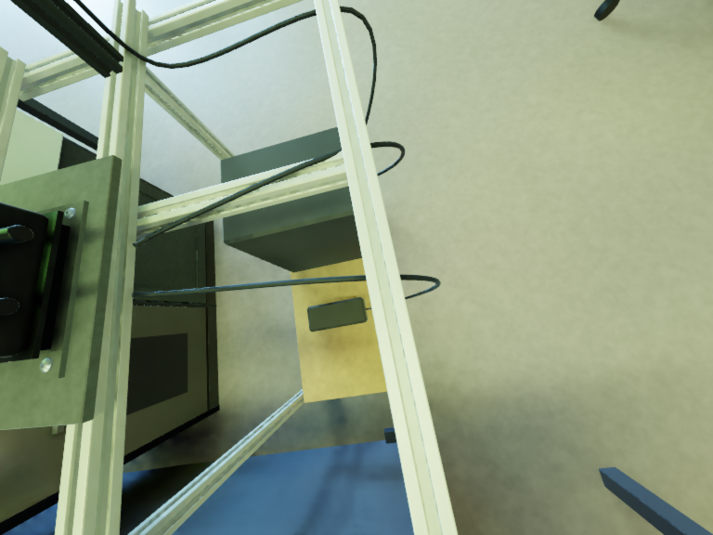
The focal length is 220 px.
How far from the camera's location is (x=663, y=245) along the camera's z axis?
62.9cm

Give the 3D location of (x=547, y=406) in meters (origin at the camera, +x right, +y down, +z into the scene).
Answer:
(0.511, 0.372, 0.596)

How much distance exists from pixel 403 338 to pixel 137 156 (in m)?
0.283

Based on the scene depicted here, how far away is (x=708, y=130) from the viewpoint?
0.671 meters

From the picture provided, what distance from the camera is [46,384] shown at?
0.473 ft

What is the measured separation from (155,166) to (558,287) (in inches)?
63.48

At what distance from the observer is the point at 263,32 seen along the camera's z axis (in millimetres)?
240

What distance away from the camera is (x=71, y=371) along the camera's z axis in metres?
0.143

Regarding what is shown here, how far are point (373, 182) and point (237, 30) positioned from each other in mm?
1582

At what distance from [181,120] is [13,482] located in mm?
615

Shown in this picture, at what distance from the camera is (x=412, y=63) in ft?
2.922

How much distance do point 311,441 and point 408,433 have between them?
0.727 meters

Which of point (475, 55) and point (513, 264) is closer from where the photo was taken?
point (513, 264)

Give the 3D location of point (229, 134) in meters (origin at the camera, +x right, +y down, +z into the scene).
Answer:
(-0.551, -0.579, 0.967)

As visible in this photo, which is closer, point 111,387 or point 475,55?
point 111,387

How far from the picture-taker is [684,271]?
0.609 meters

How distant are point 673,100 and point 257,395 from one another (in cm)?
162.4

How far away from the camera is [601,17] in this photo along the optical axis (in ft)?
2.572

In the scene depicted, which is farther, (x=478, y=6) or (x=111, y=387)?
(x=478, y=6)

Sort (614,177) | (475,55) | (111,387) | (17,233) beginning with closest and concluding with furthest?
(17,233)
(111,387)
(614,177)
(475,55)

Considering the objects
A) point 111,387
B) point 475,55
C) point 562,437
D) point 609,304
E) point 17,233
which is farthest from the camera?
point 475,55

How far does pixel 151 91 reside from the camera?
12.28 inches

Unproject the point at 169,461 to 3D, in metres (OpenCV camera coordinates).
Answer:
(-0.609, 0.630, 0.725)
